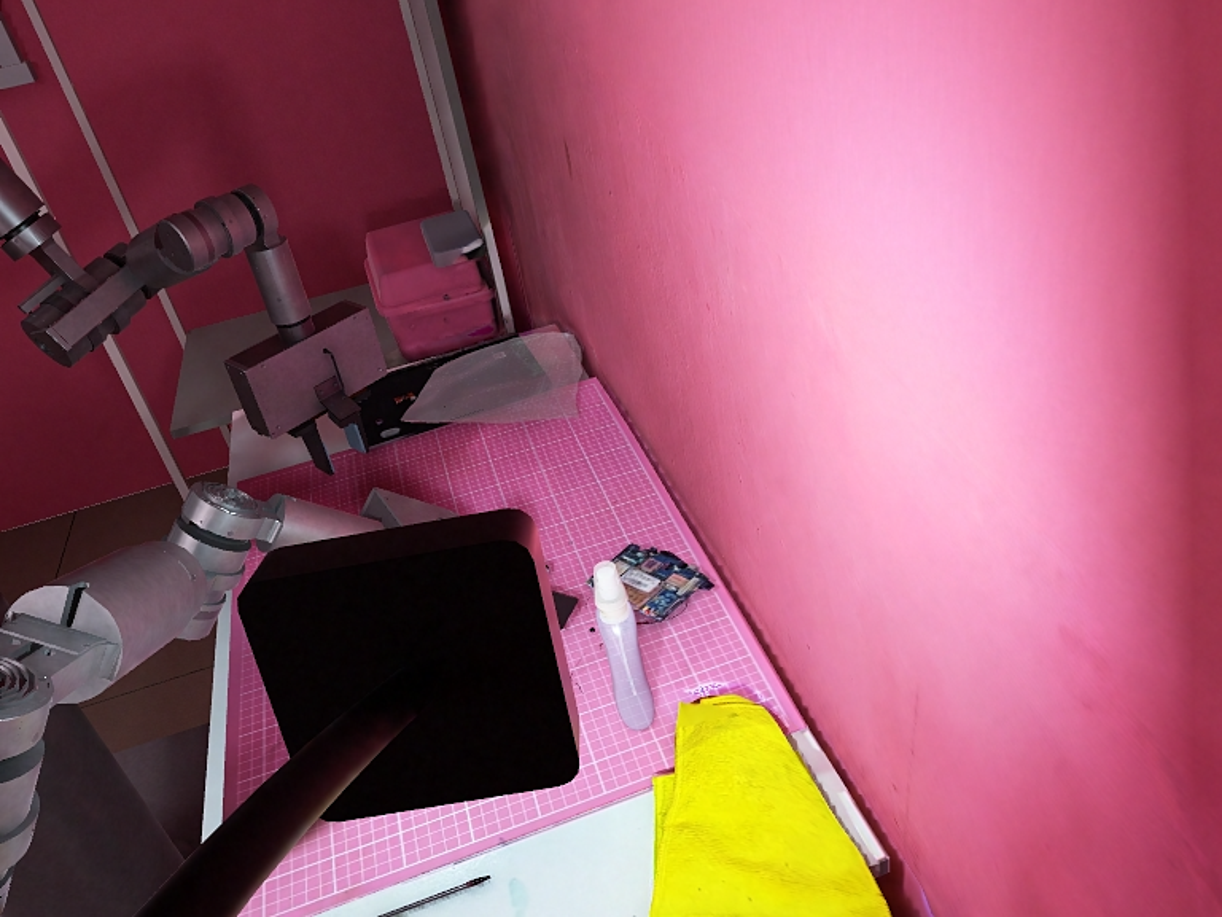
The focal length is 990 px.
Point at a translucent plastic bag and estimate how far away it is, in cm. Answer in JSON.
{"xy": [538, 378], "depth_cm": 119.8}
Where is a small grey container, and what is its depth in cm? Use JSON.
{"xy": [443, 234], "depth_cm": 167.6}
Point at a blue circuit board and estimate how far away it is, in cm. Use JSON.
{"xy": [637, 565], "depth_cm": 92.1}
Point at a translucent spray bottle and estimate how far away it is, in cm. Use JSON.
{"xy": [637, 702], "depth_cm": 75.2}
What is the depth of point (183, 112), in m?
2.223
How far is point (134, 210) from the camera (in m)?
2.299
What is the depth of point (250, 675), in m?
0.892
